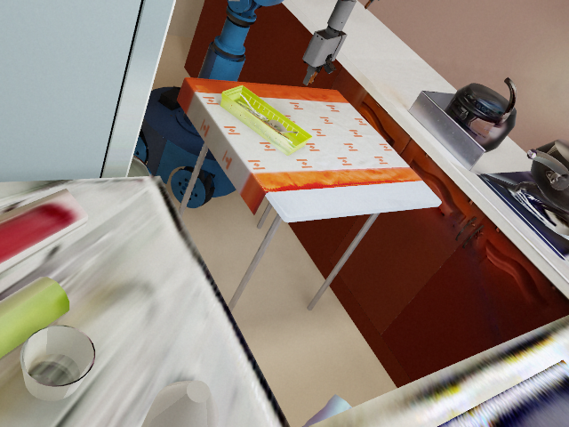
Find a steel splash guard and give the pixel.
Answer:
(431,119)

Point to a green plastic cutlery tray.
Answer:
(231, 96)

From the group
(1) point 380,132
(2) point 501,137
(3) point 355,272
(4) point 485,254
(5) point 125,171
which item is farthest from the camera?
(3) point 355,272

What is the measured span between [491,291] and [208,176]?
124.0cm

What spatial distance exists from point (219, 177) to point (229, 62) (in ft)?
1.638

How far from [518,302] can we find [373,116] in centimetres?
88.1

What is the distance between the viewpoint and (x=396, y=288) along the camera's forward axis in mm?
2067

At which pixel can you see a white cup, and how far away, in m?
[44, 367], 0.753 m

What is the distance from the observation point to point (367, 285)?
2.188 m

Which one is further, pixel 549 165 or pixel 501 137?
pixel 501 137

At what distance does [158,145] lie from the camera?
2271 mm

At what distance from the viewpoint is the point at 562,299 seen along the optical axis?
155.7 centimetres

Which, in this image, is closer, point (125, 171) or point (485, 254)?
point (125, 171)

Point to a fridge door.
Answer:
[115,163]

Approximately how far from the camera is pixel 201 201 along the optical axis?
2.304m

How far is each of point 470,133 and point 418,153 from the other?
0.203 m

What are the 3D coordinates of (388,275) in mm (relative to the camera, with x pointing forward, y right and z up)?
(2094, 415, -247)

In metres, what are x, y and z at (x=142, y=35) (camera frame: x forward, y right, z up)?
(0.969, -0.262, 0.330)

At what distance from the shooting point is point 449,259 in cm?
185.9

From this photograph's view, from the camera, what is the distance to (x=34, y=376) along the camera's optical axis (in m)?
0.739

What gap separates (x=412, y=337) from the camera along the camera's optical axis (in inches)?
79.62
